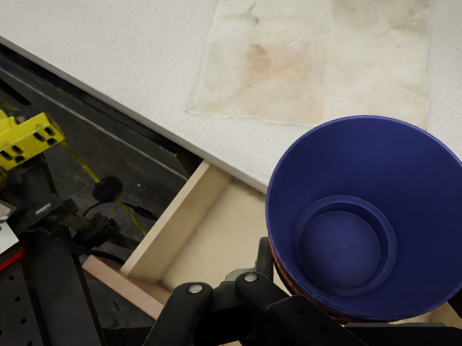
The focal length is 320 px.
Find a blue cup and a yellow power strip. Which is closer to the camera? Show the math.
Blue cup: pixel (403, 207), depth ≈ 16.1 cm
Yellow power strip: pixel (26, 143), depth ≈ 37.6 cm
Compare the depths: 16.1 < 37.6
Closer: blue cup
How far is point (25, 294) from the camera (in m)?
0.347
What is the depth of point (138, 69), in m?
0.424
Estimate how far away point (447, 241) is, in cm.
13.1
